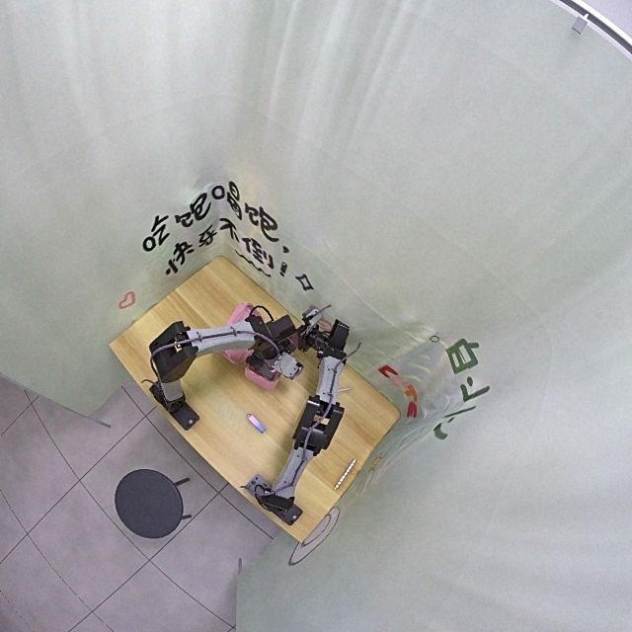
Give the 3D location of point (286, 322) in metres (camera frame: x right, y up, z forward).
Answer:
(-0.080, -0.018, 0.870)

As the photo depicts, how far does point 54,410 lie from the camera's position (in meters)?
1.42

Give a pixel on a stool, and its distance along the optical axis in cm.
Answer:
(156, 505), 103.1 cm

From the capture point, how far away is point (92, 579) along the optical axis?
1.02 meters

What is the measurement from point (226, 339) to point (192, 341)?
0.09m

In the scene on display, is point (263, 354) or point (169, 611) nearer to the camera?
point (263, 354)

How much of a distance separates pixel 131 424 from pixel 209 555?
33.79 inches

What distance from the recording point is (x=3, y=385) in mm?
1356

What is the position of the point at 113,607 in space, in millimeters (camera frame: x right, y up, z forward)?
(-1141, -1641, 971)

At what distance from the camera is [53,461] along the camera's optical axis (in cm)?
128.4

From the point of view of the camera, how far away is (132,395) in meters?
1.61

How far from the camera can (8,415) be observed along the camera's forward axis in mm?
1291

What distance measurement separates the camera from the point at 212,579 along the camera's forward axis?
4.056 feet

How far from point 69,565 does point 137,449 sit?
921 mm

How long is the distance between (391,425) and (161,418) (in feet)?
4.17

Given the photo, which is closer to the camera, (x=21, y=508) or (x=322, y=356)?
(x=322, y=356)

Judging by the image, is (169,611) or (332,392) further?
(169,611)

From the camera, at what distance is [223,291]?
4.048 ft
